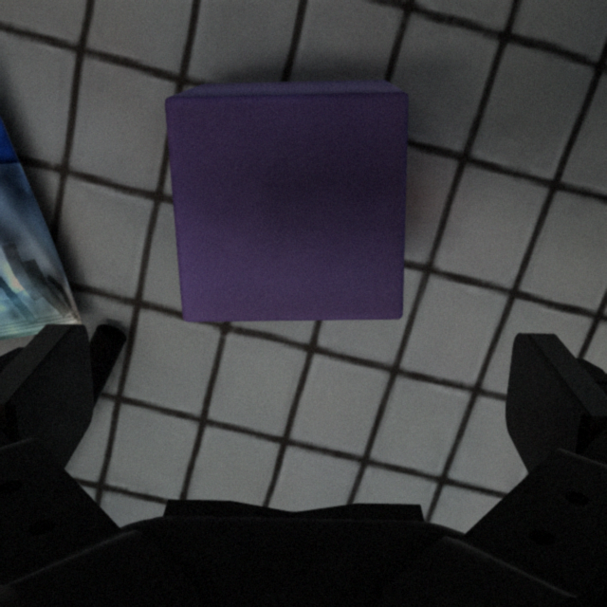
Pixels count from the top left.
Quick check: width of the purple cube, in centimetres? Approximately 7.0 cm.
